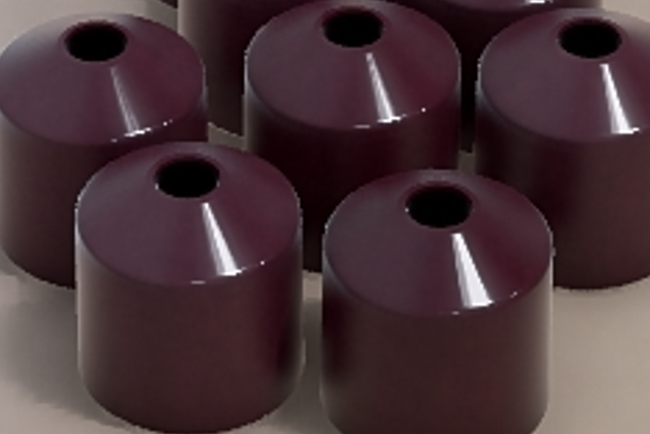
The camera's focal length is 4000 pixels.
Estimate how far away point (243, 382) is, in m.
0.521
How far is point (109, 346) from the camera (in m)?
0.522
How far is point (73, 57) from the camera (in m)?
0.539
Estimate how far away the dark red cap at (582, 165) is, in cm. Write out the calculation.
True size ≈ 3.8 cm
Edge pixels: (576, 288), (590, 8)
Apparent size = √((590 - 576)² + (288 - 8)²) = 280 px
Depth = focal length · true size / apparent size = 4000 · 3.8 / 280 = 54.3 cm
